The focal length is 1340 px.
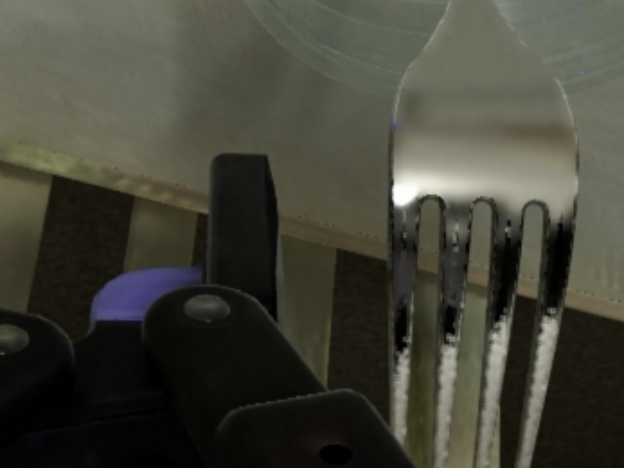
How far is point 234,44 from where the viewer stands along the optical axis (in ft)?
1.193

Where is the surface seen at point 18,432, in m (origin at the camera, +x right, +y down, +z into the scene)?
(-0.025, 0.017, 0.113)

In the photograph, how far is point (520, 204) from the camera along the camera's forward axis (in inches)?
6.93

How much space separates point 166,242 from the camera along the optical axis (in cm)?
53.7

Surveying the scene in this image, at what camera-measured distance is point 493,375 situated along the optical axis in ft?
0.590

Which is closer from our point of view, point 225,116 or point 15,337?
point 15,337

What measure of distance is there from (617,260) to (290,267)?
0.489 ft

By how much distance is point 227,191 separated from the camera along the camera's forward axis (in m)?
0.154

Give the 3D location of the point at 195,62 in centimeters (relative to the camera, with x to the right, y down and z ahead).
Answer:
(-3.2, -4.7, 36.8)

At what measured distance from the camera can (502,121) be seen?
0.177 m

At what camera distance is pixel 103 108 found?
0.382 m

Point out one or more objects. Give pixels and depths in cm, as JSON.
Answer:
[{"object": "fork", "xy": [468, 130], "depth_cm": 17.7}]

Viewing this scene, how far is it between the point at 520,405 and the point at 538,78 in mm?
1963

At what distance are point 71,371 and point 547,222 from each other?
79mm

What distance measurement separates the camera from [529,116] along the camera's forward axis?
0.178 m

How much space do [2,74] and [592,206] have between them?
18.8cm
